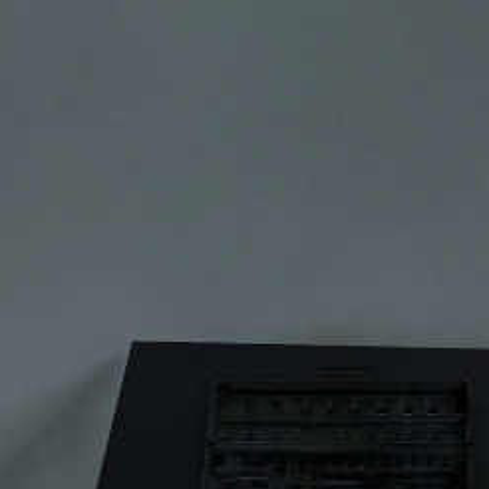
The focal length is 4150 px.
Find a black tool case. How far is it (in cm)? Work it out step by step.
Pixel: (313, 430)
Opposite edges: (207, 449), (470, 449)
Apparent size = 470 − 207 = 263 px
Real size ≈ 22.4 cm
Depth = focal length × real size / apparent size = 4150 × 22.4 / 263 = 353.5 cm
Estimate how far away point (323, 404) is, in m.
3.626
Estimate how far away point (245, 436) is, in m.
3.587
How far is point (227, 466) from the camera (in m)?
3.518
